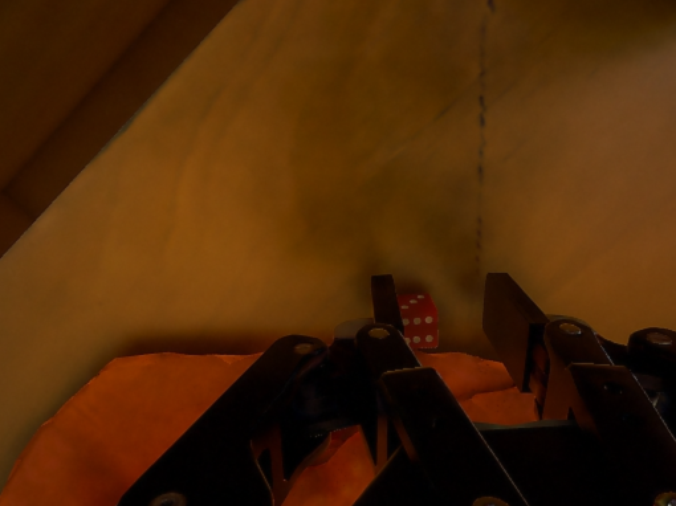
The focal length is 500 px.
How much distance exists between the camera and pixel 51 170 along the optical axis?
0.374 meters

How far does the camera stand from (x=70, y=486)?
0.186 m

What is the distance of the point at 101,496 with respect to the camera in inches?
7.50

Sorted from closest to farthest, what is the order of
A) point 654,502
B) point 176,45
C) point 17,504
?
point 654,502, point 17,504, point 176,45

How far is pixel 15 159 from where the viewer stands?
34.7cm

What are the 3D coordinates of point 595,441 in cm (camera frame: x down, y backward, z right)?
(3.2, -8.5, 4.4)

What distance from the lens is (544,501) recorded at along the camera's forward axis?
78mm

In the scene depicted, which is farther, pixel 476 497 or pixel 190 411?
pixel 190 411

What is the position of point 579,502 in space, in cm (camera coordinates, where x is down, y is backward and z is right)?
(3.8, -7.8, 3.7)

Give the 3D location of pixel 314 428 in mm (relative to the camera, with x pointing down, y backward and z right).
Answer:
(41, -119, -5)

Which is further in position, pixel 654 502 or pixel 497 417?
pixel 497 417

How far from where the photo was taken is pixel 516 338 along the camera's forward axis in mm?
141

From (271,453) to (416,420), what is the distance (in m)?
0.032

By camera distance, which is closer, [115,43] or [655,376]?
[655,376]

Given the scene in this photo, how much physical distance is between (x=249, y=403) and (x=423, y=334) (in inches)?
3.30

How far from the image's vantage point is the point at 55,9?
0.227 m

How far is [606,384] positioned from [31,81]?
11.94 inches

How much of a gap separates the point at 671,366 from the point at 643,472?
0.150ft

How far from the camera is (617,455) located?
0.257 ft

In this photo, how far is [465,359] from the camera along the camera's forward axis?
18.1 centimetres

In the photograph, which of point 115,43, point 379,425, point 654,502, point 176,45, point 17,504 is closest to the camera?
point 654,502

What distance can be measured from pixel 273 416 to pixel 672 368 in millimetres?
88

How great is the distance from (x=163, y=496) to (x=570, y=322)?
100mm
